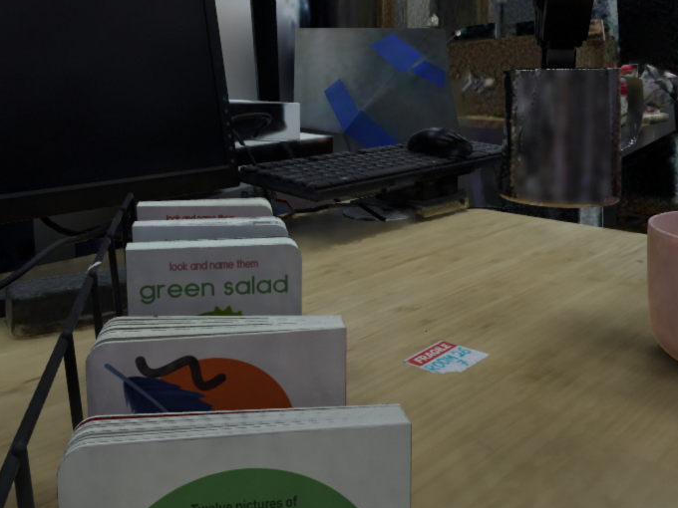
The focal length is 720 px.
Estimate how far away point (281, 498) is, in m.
0.18
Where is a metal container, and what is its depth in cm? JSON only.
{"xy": [582, 162], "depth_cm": 43.6}
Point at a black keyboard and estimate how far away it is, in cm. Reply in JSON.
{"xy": [340, 182], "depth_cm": 76.6}
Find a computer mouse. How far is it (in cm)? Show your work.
Location: (454, 146)
Edge pixels: (408, 139), (470, 143)
Apparent size = √((470 − 408)² + (143 − 139)²) = 62 px
Physical size ≈ 8.4 cm
Depth = focal length × physical size ÷ apparent size = 720 × 8.4 ÷ 62 = 97.5 cm
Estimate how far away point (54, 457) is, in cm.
36.2
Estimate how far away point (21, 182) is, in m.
0.59
